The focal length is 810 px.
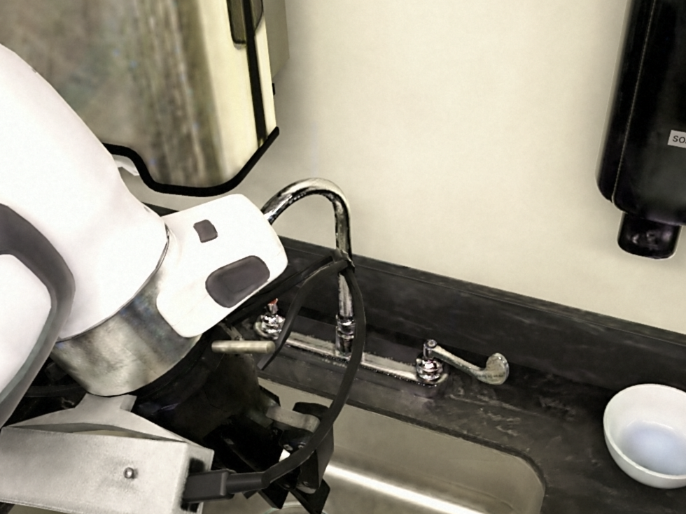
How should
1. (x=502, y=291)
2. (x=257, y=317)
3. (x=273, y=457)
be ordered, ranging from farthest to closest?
(x=257, y=317)
(x=502, y=291)
(x=273, y=457)

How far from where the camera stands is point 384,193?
2.946 ft

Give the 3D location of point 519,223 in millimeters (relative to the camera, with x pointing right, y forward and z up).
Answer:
(187, 854, 35)

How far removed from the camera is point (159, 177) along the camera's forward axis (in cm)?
70.8

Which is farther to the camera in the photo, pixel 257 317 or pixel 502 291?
pixel 257 317

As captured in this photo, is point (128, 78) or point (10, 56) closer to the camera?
point (10, 56)

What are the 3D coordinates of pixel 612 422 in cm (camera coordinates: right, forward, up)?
(29.1, 87.4, -17.9)

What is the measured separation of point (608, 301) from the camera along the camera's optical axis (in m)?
0.88

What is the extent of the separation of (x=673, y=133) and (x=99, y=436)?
0.46 meters

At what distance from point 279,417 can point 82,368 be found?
0.12 metres

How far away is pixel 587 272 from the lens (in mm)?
862

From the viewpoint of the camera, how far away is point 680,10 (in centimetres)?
54.3

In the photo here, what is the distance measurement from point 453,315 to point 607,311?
175mm

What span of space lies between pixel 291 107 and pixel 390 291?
0.25m

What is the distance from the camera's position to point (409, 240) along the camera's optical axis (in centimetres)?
93.0

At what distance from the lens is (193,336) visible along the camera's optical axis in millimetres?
403

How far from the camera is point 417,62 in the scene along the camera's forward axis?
0.78m

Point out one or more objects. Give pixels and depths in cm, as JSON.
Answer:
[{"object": "white bowl", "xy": [657, 429], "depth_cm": 88.9}, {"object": "gooseneck tap spout", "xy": [281, 201], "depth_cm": 74.6}, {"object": "tap lever", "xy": [499, 374], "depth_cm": 85.5}]
